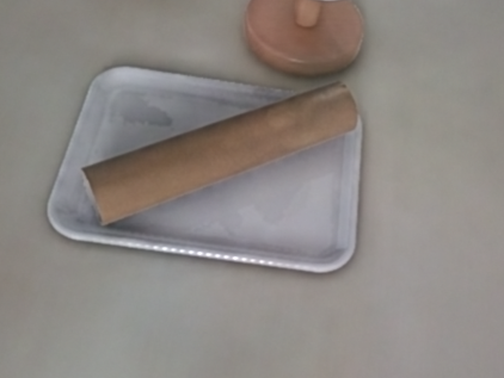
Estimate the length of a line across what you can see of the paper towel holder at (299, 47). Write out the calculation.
Real span ≈ 12.4 cm
Edges: (245, 16), (359, 46)
Span in pixels = √((359 − 245)² + (46 − 16)²) = 118 px
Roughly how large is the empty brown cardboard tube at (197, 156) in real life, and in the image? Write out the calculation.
Real span ≈ 24.5 cm
Edges: (89, 197), (353, 98)
Span in pixels = √((353 − 89)² + (197 − 98)²) = 282 px
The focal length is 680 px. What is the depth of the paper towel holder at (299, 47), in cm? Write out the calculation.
Depth = focal length × real span ÷ span in pixels = 680 × 12.4 ÷ 118 = 71.5 cm
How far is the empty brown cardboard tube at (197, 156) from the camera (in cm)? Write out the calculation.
Depth = focal length × real span ÷ span in pixels = 680 × 24.5 ÷ 282 = 59.1 cm
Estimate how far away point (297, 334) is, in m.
0.547
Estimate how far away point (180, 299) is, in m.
0.549
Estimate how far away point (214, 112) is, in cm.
65.8
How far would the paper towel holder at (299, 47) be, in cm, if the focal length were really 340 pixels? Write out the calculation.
Depth = focal length × real span ÷ span in pixels = 340 × 12.4 ÷ 118 = 35.7 cm
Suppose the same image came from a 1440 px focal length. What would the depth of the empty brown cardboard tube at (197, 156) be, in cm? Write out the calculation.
Depth = focal length × real span ÷ span in pixels = 1440 × 24.5 ÷ 282 = 125.1 cm
